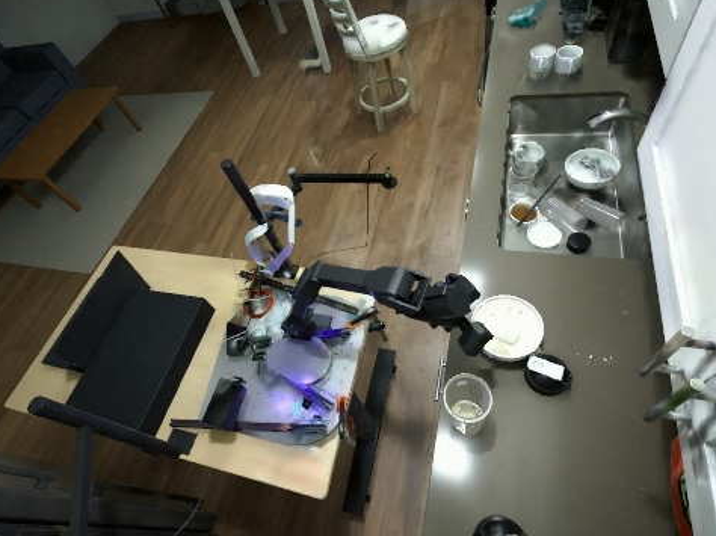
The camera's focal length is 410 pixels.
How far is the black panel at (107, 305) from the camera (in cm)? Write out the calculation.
True size ~ 42.1 cm
Endpoints: (62, 368), (134, 269)
Size in pixels = sqrt((134 - 62)**2 + (368 - 269)**2) = 122 px
Distance from the camera = focal length * true size / size in pixels = 410 * 42.1 / 122 = 141.5 cm
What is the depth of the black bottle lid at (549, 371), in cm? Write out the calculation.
True size ~ 9.5 cm
Endpoints: (532, 389), (561, 360)
Size in pixels = sqrt((561 - 532)**2 + (389 - 360)**2) = 41 px
Distance from the camera = focal length * true size / size in pixels = 410 * 9.5 / 41 = 95.0 cm
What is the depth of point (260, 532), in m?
1.74
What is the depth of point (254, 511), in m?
1.80
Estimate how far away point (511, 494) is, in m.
0.85
